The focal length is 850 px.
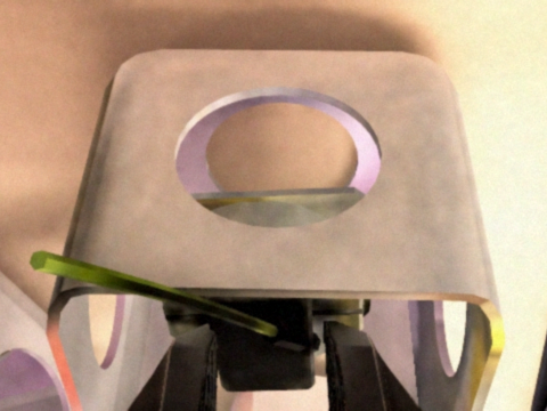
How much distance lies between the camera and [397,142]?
16.4 centimetres

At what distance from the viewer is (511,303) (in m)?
0.267

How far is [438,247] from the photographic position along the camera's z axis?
146 mm

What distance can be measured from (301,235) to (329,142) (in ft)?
0.247

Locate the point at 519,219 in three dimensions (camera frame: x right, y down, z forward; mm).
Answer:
(69, 4, 239)

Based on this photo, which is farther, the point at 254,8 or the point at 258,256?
the point at 254,8

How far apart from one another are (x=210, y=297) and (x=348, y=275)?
0.042 meters

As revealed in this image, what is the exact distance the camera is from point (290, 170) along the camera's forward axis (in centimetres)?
22.7

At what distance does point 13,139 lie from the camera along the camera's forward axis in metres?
0.220

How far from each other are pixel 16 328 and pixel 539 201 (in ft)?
0.498

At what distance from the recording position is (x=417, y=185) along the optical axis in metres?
0.156

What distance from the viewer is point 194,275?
142mm

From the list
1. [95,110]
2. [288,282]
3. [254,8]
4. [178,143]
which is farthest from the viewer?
[95,110]

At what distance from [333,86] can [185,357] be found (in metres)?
0.063

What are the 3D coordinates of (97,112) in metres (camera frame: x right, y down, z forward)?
(-0.044, -0.023, 0.213)

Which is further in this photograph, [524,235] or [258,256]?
[524,235]

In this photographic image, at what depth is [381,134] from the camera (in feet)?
0.544
